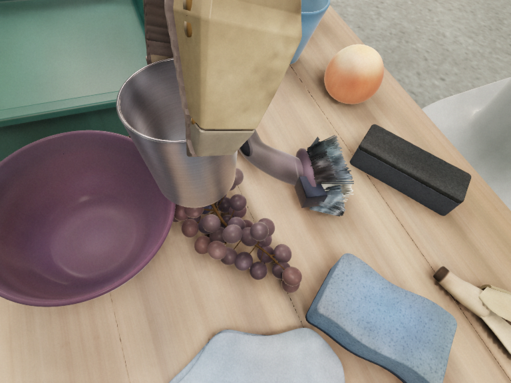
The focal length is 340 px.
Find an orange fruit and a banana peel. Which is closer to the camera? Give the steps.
Orange fruit: at (350, 71), depth: about 43.0 cm
Banana peel: at (492, 297), depth: about 32.4 cm
Comparison: 32.4 < 43.0
Answer: banana peel
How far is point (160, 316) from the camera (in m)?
0.302
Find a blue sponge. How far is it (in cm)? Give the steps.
Pixel: (380, 338)
Endpoints: (366, 360), (407, 290)
Size in the image = sqrt((407 - 366)^2 + (360 - 290)^2) = 81 px
True size: about 7.0 cm
Depth = focal length * true size / size in the image = 340 * 7.0 / 81 = 29.4 cm
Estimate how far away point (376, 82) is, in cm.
44.2
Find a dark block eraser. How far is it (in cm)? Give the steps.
Pixel: (376, 157)
Endpoints: (361, 141), (464, 199)
Size in the image = sqrt((464 - 361)^2 + (199 - 141)^2) = 118 px
True size: about 12.6 cm
Depth = focal length * true size / size in the image = 340 * 12.6 / 118 = 36.3 cm
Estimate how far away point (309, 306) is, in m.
0.323
